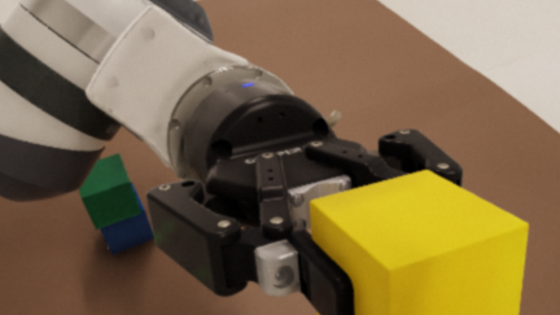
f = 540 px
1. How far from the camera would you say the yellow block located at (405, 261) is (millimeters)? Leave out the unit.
142
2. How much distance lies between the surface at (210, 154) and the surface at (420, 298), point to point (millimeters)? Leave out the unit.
145
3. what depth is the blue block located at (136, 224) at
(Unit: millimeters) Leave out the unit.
581
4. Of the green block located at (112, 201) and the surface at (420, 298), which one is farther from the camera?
green block located at (112, 201)
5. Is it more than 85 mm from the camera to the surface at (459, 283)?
Yes
